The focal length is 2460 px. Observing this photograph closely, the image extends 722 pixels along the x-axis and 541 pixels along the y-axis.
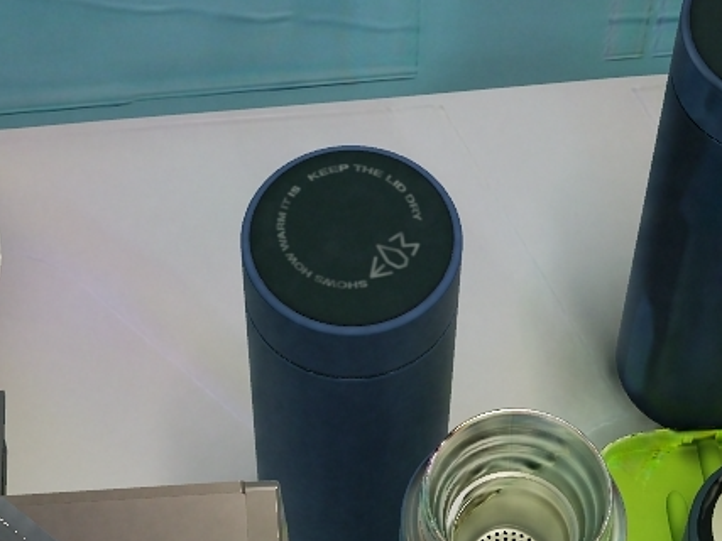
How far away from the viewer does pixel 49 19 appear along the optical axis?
3.080 feet

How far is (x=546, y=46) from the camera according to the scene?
994mm

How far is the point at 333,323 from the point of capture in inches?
26.96

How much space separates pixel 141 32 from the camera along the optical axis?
3.130 ft

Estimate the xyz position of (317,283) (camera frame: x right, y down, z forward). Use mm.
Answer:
(-12, 4, 691)

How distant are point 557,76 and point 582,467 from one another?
356mm

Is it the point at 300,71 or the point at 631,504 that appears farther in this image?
the point at 300,71

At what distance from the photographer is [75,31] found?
947 mm

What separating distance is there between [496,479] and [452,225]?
0.241 feet

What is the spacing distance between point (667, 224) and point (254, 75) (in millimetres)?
240

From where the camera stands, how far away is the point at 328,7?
955 millimetres

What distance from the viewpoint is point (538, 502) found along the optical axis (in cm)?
70.6

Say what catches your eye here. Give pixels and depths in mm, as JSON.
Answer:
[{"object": "dark blue cylinder", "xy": [317, 300], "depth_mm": 688}]

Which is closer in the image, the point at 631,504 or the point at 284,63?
the point at 631,504

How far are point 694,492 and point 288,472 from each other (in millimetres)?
189

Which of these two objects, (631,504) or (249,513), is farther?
(631,504)

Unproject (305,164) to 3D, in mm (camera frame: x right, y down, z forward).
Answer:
(-16, -31, 711)

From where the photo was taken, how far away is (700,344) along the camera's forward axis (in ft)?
2.788
